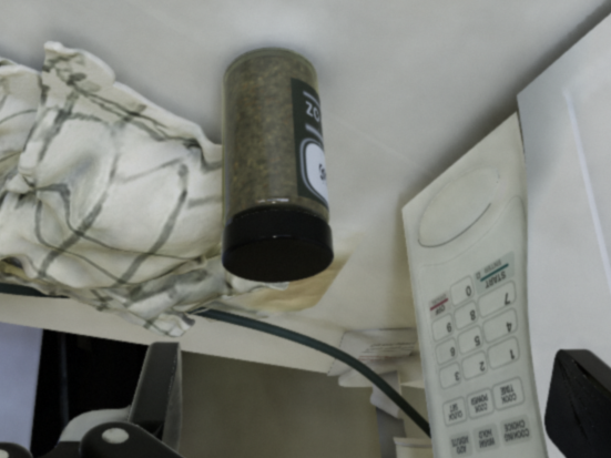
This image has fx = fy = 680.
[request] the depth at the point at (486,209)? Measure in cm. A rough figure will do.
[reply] 33 cm
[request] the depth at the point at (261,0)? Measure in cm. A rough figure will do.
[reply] 27 cm
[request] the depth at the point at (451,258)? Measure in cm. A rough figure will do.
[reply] 35 cm
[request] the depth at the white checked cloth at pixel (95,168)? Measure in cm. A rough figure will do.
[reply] 33 cm
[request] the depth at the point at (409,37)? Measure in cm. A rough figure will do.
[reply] 30 cm
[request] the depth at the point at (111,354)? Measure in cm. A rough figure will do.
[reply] 175 cm
